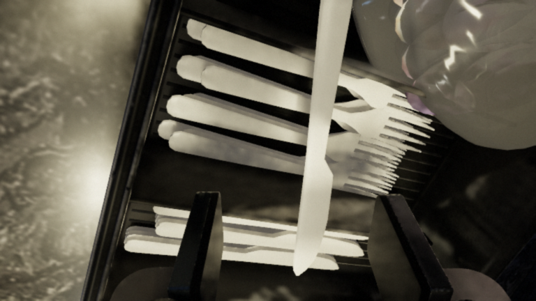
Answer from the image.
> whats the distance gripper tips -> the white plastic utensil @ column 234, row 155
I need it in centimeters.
Approx. 11.2 centimeters
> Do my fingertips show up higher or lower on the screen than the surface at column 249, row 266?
Higher
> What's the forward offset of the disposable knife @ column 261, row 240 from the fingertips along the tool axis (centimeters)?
Approx. 11.1 centimeters
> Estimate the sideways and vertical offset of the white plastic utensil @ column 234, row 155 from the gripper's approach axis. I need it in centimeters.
Left by 2.8 centimeters, down by 3.5 centimeters
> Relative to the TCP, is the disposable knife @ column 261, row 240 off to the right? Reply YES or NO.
NO
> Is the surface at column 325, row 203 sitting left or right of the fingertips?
Right
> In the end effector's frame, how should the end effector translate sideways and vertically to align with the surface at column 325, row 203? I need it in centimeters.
Right by 2.1 centimeters, down by 4.6 centimeters
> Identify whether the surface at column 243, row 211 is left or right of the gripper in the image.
Left
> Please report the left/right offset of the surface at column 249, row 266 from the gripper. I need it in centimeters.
Left by 2.2 centimeters
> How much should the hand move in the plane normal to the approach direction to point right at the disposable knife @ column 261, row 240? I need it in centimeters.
Left by 1.3 centimeters, down by 10.4 centimeters
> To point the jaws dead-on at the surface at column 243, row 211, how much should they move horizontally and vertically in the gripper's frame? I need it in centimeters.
Left by 2.1 centimeters, down by 4.9 centimeters
